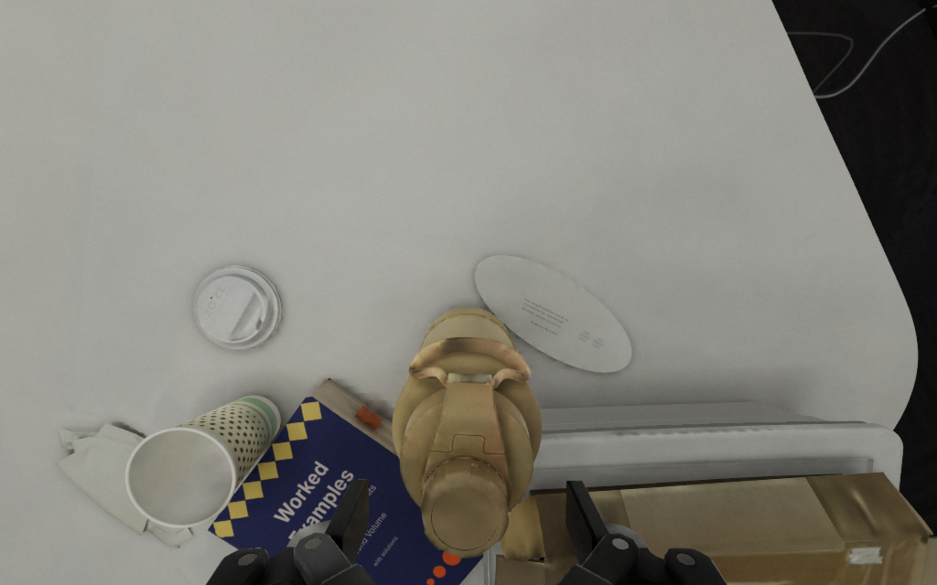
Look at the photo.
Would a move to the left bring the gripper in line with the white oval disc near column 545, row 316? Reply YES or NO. NO.
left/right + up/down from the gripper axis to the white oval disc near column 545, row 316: In the gripper's frame, pointing the fingers straight at the white oval disc near column 545, row 316 calls for a shift of 3.3 inches right and 1.7 inches up.
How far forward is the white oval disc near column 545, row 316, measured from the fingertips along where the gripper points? Along where the gripper points, the separation between its tips and the white oval disc near column 545, row 316 is 9.6 inches.
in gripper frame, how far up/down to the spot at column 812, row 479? The TCP, moving up or down in the end effector's frame to center on the spot at column 812, row 479, needs to go 2.1 inches down.
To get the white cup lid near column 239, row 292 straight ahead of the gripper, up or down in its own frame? In the tool frame, pointing straight at the white cup lid near column 239, row 292 requires the gripper to move up.
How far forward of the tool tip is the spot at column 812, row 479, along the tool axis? The approach-axis offset between the TCP and the spot at column 812, row 479 is 3.8 inches.
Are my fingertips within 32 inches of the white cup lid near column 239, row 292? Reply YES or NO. YES.
